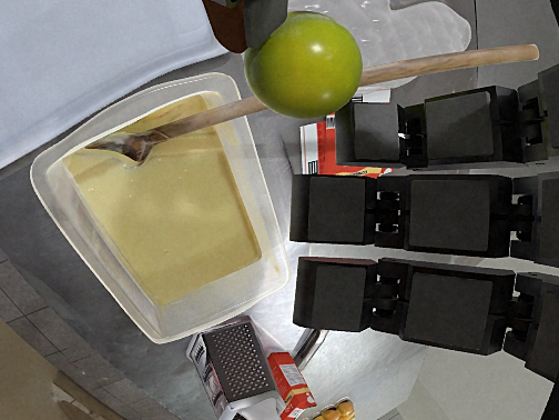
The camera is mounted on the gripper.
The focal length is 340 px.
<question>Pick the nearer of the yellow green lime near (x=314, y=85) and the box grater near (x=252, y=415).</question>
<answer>The yellow green lime</answer>
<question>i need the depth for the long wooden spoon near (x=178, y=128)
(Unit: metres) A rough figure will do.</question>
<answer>0.26 metres</answer>
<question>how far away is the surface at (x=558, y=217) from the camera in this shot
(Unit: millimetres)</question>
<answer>83 millimetres</answer>
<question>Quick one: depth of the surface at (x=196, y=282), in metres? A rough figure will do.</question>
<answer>0.40 metres</answer>
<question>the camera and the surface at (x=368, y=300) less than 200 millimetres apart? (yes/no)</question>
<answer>Yes</answer>
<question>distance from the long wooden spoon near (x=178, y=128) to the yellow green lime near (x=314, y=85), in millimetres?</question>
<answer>170 millimetres</answer>
